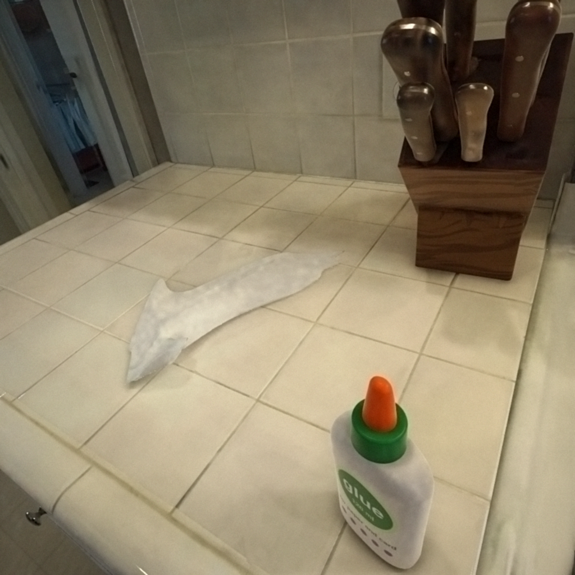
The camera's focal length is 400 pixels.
(1) For the knife at pixel (522, 32) and pixel (228, 557), whose distance to the camera is larger?
Solution: pixel (228, 557)
(2) For the wooden handled utensil at pixel (473, 97) and the white glue bottle at pixel (396, 532), whose distance to the camera is larger?
Solution: the wooden handled utensil
(3) For pixel (472, 282) and pixel (246, 155), whose distance to the camera is larger?
Solution: pixel (246, 155)
